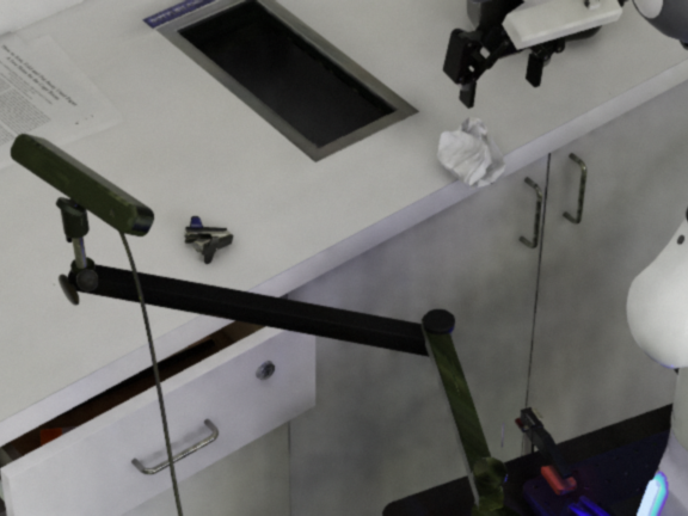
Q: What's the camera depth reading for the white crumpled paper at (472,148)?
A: Roughly 2.54 m.
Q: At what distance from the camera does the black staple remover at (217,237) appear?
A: Maybe 2.42 m.
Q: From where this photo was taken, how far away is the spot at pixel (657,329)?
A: It's roughly 1.91 m from the lens.
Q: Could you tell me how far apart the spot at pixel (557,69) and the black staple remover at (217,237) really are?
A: 0.56 m or so.
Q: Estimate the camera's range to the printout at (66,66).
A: 2.72 m from the camera.
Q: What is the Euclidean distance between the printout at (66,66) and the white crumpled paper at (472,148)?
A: 0.56 m
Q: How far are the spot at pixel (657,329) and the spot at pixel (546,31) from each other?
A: Roughly 0.47 m in a straight line.
